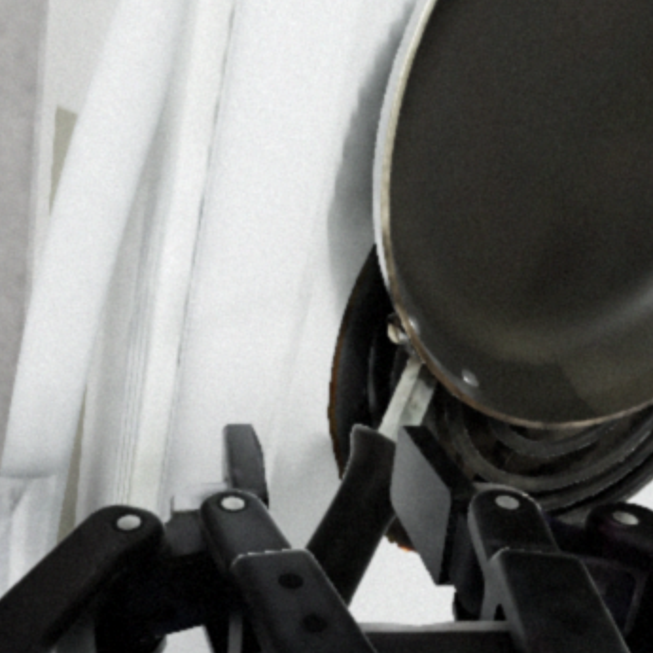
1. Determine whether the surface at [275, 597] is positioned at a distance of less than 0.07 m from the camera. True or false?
False
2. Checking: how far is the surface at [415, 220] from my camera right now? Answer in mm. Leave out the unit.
264
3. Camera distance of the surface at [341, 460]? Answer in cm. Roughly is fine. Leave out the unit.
30
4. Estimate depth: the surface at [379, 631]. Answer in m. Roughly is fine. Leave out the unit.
0.09
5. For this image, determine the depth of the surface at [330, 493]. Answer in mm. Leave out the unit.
309
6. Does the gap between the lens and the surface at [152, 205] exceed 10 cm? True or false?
True
